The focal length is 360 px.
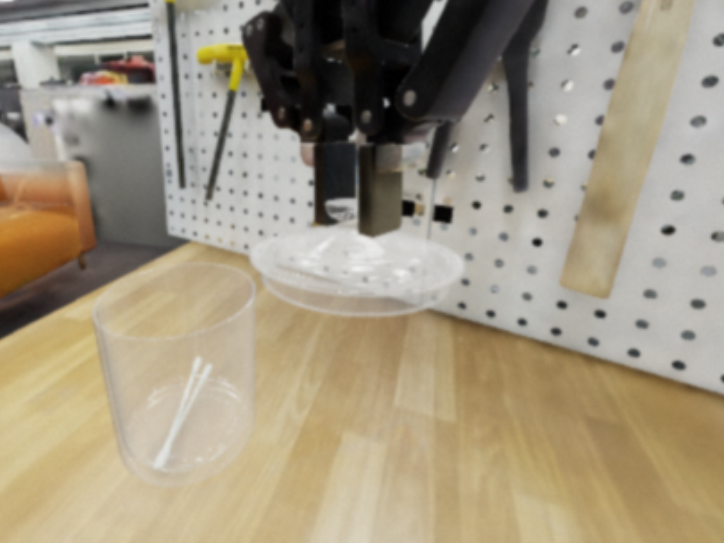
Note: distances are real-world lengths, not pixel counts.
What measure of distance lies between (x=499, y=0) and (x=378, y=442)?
238 mm

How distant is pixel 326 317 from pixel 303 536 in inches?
7.66

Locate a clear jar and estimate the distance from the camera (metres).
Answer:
[176, 333], 0.247 metres

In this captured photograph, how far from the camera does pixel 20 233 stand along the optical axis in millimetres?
1376

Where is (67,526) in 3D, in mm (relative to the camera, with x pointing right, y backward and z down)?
(-150, -179, 123)

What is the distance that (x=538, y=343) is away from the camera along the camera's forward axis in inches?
14.68

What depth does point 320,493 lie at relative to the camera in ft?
0.72

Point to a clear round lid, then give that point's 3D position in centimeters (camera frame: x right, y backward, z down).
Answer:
[347, 268], at (-0.9, -13.4, -0.3)

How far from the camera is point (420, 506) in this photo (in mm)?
223

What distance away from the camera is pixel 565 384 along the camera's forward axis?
1.072 feet

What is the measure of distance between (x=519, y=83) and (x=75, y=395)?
39.7cm

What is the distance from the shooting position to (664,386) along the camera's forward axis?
0.34 meters

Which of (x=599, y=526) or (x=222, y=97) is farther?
(x=222, y=97)

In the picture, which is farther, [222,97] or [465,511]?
[222,97]

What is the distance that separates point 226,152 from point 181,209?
0.439ft

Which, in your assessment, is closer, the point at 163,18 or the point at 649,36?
the point at 649,36

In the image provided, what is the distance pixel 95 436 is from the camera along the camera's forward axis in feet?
0.73

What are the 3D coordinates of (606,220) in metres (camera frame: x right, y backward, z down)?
(0.144, -0.255, -0.038)

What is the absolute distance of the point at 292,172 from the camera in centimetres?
41.0

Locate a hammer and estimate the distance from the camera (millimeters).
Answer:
(621, 134), 243 millimeters
